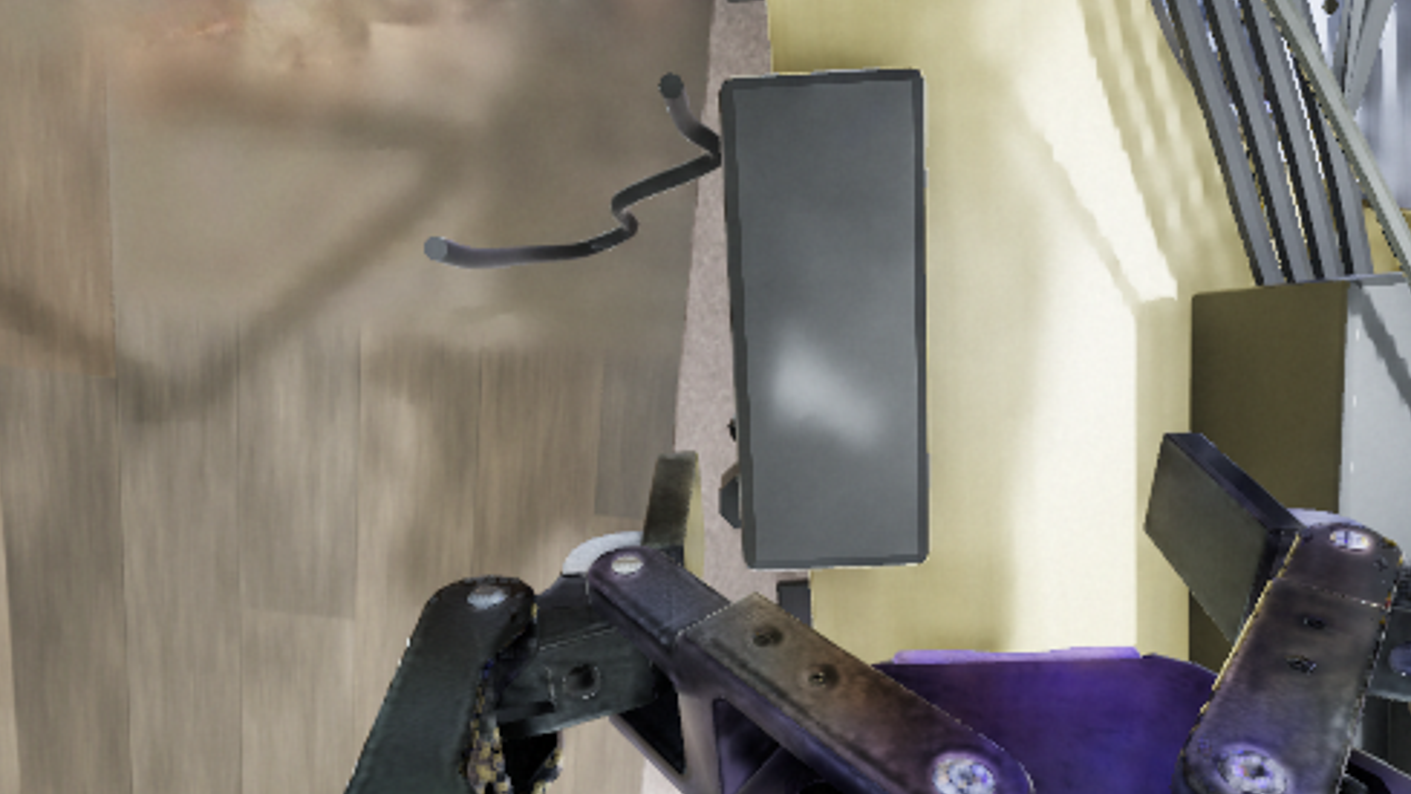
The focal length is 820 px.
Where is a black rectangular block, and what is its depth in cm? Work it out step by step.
Location: (841, 437)
Endpoints: (821, 72), (834, 568)
Apparent size = √((834 - 821)² + (568 - 72)²) = 496 px
True size ≈ 15.7 cm
Distance from the camera = focal length × true size / apparent size = 820 × 15.7 / 496 = 26.0 cm
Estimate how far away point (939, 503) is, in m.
0.310
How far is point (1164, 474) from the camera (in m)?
0.151
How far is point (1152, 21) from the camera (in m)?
0.279
